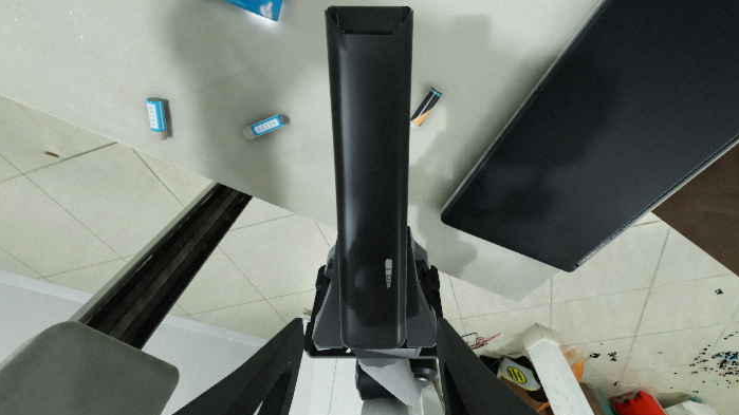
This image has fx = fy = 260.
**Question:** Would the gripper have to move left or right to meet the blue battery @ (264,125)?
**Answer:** left

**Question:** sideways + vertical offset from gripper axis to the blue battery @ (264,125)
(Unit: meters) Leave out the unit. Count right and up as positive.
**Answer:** (-0.133, 0.063)

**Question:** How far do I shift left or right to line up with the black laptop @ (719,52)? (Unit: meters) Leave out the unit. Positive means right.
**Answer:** 0.320

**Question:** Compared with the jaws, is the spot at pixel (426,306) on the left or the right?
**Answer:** right

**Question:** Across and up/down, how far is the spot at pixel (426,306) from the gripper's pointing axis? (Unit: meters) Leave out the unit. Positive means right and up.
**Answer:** (0.031, -0.030)

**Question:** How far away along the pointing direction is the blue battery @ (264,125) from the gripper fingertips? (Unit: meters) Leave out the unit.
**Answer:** 0.217

